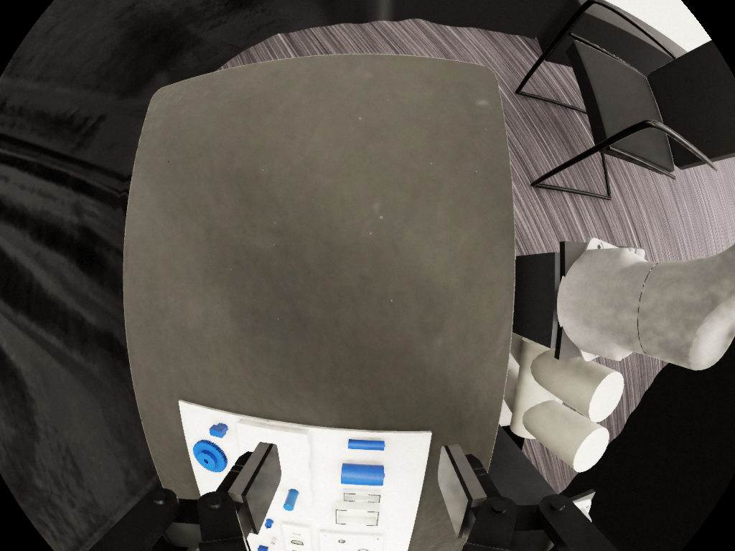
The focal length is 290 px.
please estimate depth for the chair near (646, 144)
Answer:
59.8 centimeters
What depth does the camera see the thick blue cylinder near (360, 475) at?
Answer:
32.0 centimeters
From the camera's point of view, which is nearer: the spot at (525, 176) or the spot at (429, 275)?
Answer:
The spot at (429, 275)
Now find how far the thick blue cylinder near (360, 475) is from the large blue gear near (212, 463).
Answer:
23.1 centimeters
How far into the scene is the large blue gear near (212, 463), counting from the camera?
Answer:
33.2 centimeters
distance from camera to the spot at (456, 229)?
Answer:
34.9 centimeters
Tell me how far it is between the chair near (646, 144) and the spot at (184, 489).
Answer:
161.7 centimeters
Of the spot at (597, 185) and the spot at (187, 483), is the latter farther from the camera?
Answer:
Nope
